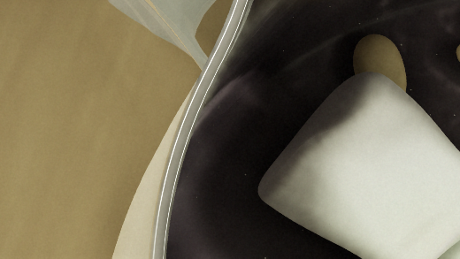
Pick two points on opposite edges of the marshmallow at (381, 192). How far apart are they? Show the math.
True size ~ 2.6 cm
Endpoints: (337, 244), (439, 127)
Size in pixels = sqrt((439 - 337)**2 + (244 - 127)**2) = 155 px
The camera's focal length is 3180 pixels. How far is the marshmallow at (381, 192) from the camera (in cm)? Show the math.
Distance from the camera = focal length * true size / size in pixels = 3180 * 2.6 / 155 = 53.3 cm
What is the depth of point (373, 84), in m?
0.543
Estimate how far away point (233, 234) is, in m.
0.558
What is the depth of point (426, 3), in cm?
57.4
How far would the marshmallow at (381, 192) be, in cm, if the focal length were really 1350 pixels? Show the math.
Distance from the camera = focal length * true size / size in pixels = 1350 * 2.6 / 155 = 22.6 cm
